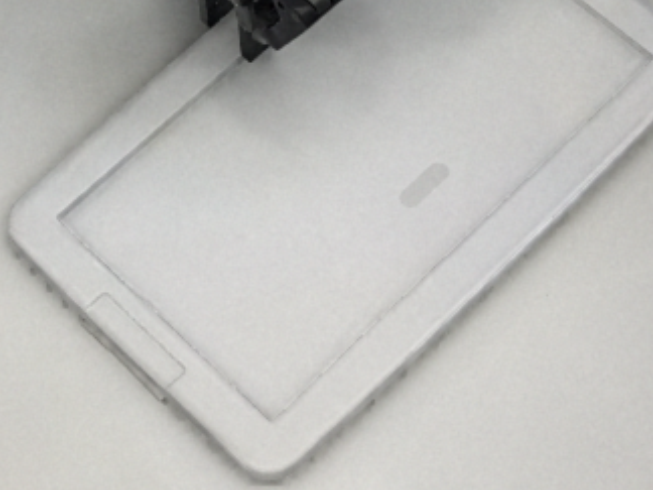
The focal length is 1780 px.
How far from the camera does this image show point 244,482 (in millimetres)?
869

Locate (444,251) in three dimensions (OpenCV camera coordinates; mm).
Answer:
(60, 3, 911)

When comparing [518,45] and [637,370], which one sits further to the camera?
[518,45]

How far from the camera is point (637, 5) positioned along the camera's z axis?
3.162 ft

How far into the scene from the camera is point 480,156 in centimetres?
93.3

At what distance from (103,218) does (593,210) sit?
0.833ft

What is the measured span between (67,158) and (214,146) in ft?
0.255

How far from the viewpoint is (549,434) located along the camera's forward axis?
879mm

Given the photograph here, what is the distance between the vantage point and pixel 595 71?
953 mm

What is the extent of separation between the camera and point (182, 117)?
94.4 cm

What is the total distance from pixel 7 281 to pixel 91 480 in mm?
118

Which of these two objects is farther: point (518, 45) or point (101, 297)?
point (518, 45)

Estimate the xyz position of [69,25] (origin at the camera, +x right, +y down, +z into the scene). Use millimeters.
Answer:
(-142, -121, 975)

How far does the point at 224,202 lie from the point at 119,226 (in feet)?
0.183

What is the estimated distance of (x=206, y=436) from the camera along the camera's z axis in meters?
0.878

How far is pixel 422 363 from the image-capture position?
89.4 cm

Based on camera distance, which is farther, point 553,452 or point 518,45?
point 518,45

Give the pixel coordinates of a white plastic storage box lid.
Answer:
(392, 103)
